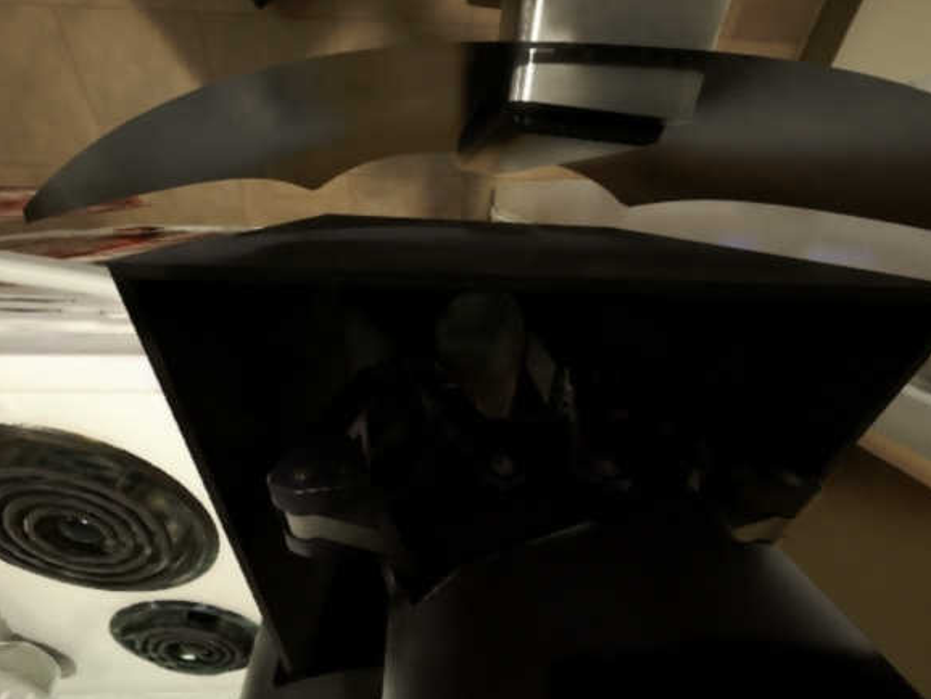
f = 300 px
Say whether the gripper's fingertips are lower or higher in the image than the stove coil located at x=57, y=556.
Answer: higher
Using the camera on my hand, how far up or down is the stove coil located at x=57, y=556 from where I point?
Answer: 0.228m down
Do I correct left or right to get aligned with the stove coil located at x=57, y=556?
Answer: left
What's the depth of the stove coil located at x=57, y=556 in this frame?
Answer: 0.284m
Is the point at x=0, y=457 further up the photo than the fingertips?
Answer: no
